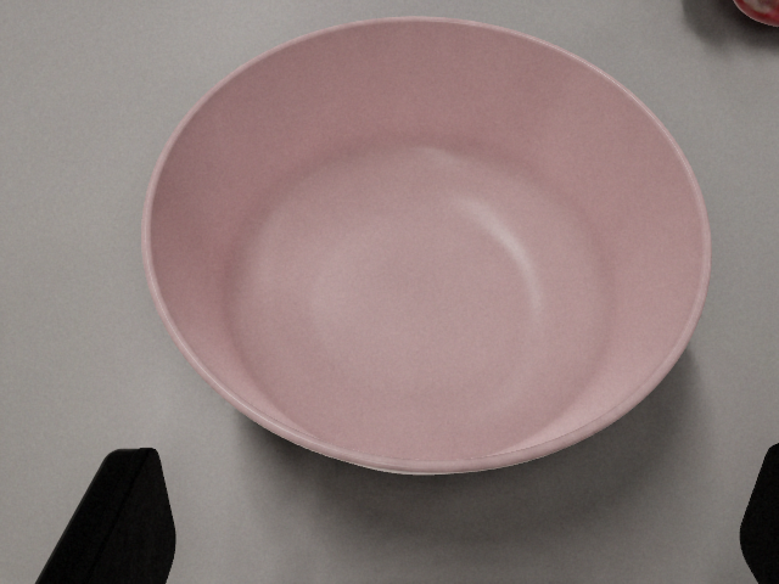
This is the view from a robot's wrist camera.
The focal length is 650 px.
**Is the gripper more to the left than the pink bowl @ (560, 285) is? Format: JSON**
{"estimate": true}

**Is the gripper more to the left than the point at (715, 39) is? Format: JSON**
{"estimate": true}

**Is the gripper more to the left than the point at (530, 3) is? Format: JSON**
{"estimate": true}

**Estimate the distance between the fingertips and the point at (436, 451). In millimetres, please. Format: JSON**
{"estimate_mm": 41}

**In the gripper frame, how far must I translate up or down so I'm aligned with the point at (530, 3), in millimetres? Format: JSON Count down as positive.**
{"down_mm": -52}

